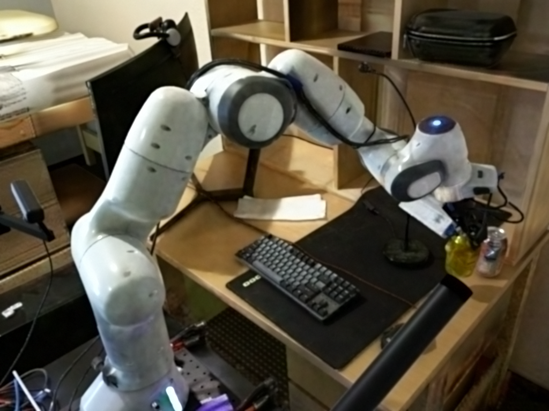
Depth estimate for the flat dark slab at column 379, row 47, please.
1.34 m

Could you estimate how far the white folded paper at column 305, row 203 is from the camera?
1.61 m

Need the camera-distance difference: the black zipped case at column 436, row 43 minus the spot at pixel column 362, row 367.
0.16 m

